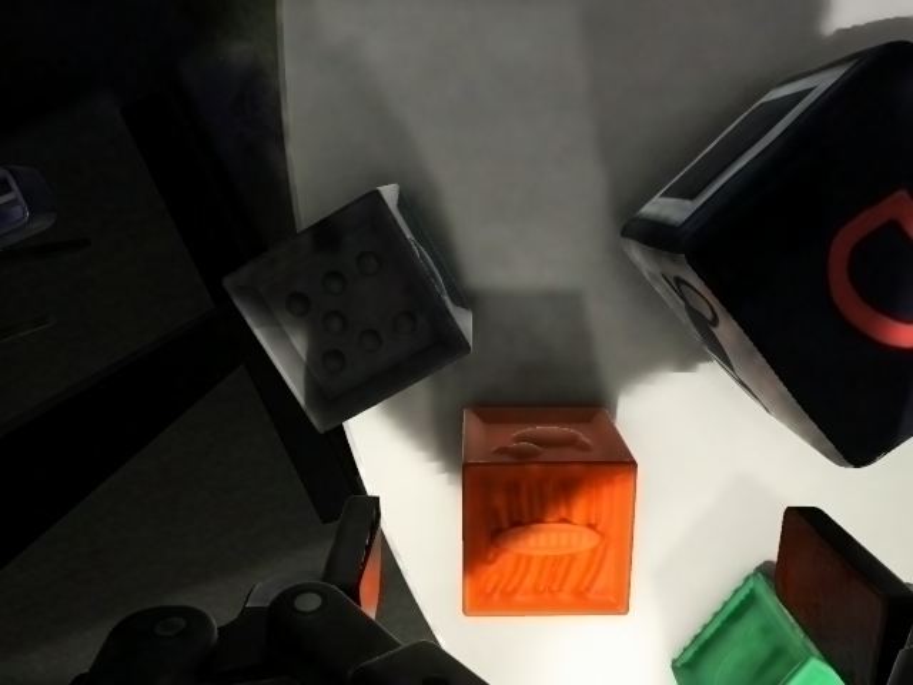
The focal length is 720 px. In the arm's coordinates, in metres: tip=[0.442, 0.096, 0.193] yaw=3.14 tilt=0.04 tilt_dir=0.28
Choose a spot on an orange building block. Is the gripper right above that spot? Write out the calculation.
Orange building block: pixel (569, 467)
Spot straight below the gripper: (532, 381)
Gap right in the image ~ 0.007 m
Gap up in the image ~ -0.011 m
Image right, in the arm's axes = (cos(yaw), sin(yaw)) = (cos(3.14), sin(3.14)) = (-1.000, 0.002)
Image up, in the arm's axes = (-sin(yaw), cos(yaw)) = (-0.002, -1.000)
Move = gap right * image right + gap up * image up = 0.007 * (-1.000, 0.002) + (-0.011) * (-0.002, -1.000) = (-0.007, 0.011) m
Goal = tip + move = (0.442, 0.096) + (-0.007, 0.011) = (0.435, 0.107) m
Distance to move = sqrt((-0.007)**2 + 0.011**2) = 0.013 m
Lined up (within 0.02 m)? 0.013 < 0.02, so yes
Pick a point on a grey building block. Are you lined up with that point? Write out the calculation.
Grey building block: pixel (373, 327)
Spot straight below the gripper: (532, 381)
Gap right in the image ~ -0.054 m
Gap up in the image ~ 0.029 m
Image right, in the arm's axes = (cos(yaw), sin(yaw)) = (cos(3.14), sin(3.14)) = (-1.000, 0.002)
Image up, in the arm's axes = (-sin(yaw), cos(yaw)) = (-0.002, -1.000)
Move = gap right * image right + gap up * image up = -0.054 * (-1.000, 0.002) + 0.029 * (-0.002, -1.000) = (0.054, -0.029) m
Goal = tip + move = (0.442, 0.096) + (0.054, -0.029) = (0.496, 0.067) m
Distance to move = sqrt(0.054**2 + (-0.029)**2) = 0.061 m
Lined up (within 0.02 m)? 0.061 >= 0.02, so no
